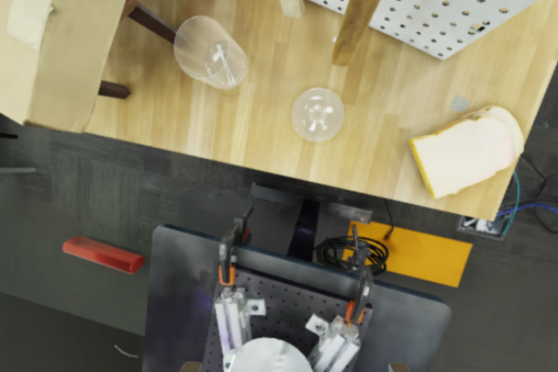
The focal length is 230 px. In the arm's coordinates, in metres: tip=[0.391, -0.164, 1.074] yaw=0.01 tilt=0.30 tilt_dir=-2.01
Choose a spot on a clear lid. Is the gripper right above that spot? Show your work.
Clear lid: pixel (315, 120)
Going straight down, the gripper lands at: (320, 157)
Offset right in the picture ≈ -0.002 m
Offset up in the picture ≈ 0.140 m
Picture right, in the arm's axes = (cos(yaw), sin(yaw)) = (cos(0.01), sin(0.01)) = (1.000, 0.010)
Picture up, in the arm's axes = (-sin(yaw), cos(yaw)) = (-0.010, 1.000)
Move = offset right × picture right + offset up × picture up = -0.002 × (1.000, 0.010) + 0.140 × (-0.010, 1.000) = (-0.003, 0.140) m
Goal = tip + move = (0.391, -0.164) + (-0.003, 0.140) = (0.388, -0.024) m
Length of the move = √((-0.003)² + 0.140²) = 0.140 m
Lined up (within 0.02 m)? 0.140 ≥ 0.02, so no
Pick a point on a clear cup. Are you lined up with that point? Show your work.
Clear cup: pixel (211, 69)
Going straight down, the gripper lands at: (320, 157)
Offset right in the picture ≈ -0.194 m
Offset up in the picture ≈ 0.236 m
Picture right, in the arm's axes = (cos(yaw), sin(yaw)) = (cos(0.01), sin(0.01)) = (1.000, 0.010)
Picture up, in the arm's axes = (-sin(yaw), cos(yaw)) = (-0.010, 1.000)
Move = offset right × picture right + offset up × picture up = -0.194 × (1.000, 0.010) + 0.236 × (-0.010, 1.000) = (-0.196, 0.234) m
Goal = tip + move = (0.391, -0.164) + (-0.196, 0.234) = (0.195, 0.070) m
Length of the move = √((-0.196)² + 0.234²) = 0.305 m
Lined up (within 0.02 m)? 0.305 ≥ 0.02, so no
